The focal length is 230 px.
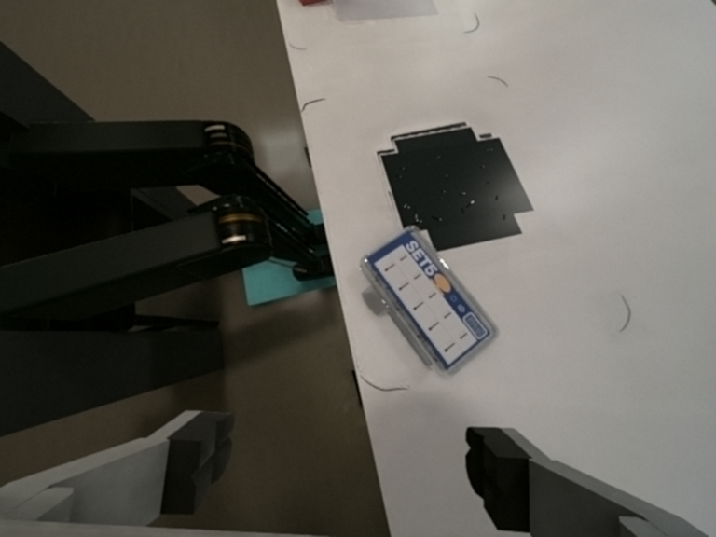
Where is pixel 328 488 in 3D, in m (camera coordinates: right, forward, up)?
(-0.100, 0.789, -0.752)

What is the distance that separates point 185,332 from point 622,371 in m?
0.918

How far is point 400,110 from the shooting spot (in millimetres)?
292

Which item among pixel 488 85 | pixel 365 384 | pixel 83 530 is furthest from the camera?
pixel 488 85

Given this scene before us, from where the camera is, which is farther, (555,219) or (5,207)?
(5,207)

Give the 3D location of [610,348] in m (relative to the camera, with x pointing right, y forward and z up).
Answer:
(0.246, 0.226, -0.078)

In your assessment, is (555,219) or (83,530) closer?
(83,530)

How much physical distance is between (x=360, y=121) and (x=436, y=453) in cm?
35.4

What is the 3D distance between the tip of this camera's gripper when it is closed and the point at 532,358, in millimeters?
222

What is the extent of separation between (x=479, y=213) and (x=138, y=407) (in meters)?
1.216

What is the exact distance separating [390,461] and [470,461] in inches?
6.11

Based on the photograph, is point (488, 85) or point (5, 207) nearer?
point (488, 85)

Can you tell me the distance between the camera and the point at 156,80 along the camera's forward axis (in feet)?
3.983

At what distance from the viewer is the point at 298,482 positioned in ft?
2.592

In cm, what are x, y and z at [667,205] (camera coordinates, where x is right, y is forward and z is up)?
(36.4, 27.3, 7.4)

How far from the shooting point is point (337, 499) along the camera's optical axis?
78.3 cm

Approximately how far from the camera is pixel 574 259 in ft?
0.817

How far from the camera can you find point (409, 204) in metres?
0.256

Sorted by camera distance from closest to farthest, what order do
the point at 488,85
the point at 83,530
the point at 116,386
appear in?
1. the point at 83,530
2. the point at 488,85
3. the point at 116,386

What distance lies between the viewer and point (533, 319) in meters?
0.230

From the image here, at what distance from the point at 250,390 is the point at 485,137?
1.005m

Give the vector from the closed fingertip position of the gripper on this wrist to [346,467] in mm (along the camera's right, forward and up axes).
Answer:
(-38, 729, -636)

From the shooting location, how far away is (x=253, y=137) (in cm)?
114.9

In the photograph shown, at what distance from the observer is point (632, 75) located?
0.328 meters

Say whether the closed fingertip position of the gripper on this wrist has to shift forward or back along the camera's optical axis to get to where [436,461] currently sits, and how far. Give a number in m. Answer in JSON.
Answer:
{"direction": "forward", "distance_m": 0.116}

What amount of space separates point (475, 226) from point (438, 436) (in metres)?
0.208

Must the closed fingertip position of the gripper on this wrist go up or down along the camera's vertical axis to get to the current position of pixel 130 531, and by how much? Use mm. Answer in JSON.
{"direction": "up", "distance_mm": 24}
